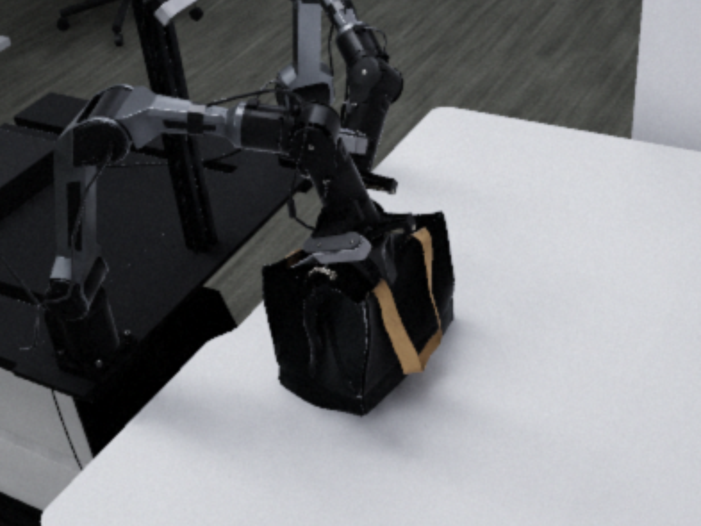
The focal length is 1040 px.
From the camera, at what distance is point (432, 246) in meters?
1.464

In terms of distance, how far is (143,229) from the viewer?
6.036ft

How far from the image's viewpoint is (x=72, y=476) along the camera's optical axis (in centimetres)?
205.7

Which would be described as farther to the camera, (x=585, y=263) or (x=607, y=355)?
(x=585, y=263)

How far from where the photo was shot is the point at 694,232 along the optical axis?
5.559ft

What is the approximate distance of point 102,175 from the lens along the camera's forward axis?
200.3 centimetres

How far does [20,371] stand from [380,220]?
61.4 centimetres

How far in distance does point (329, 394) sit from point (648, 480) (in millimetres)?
428

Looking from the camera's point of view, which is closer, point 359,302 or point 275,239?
point 359,302

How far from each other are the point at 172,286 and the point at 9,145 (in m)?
0.563

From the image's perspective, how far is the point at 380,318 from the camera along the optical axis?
1369mm

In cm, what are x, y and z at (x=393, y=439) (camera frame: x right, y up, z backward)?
(5.7, -23.5, -138.6)

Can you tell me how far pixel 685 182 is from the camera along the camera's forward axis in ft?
5.945

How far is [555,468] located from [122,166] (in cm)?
108.9

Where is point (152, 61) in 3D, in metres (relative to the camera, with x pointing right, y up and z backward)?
(-0.295, 0.300, -1.548)

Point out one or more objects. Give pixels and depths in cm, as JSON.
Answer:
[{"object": "black bag", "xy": [404, 332], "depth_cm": 138.0}]

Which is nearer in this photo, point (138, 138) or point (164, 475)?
point (138, 138)

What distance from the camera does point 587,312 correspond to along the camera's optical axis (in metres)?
1.558
